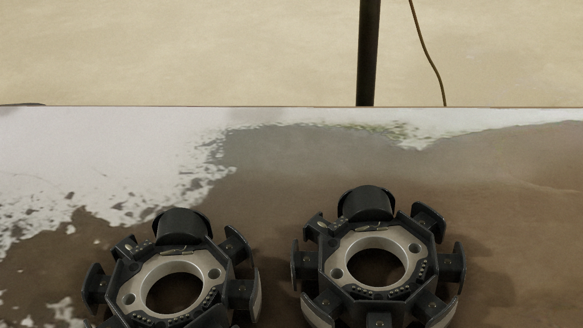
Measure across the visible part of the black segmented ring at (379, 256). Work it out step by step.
Real size ~ 8.5 cm
Endpoints: (290, 256), (465, 256)
Apparent size = 465 - 290 = 175 px
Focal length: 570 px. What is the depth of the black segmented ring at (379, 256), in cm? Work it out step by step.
Depth = focal length * real size / apparent size = 570 * 8.5 / 175 = 27.7 cm
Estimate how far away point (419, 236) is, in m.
0.289
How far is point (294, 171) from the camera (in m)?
0.362
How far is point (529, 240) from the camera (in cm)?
31.1
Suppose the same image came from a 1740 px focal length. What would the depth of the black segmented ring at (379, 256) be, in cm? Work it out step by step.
Depth = focal length * real size / apparent size = 1740 * 8.5 / 175 = 84.5 cm
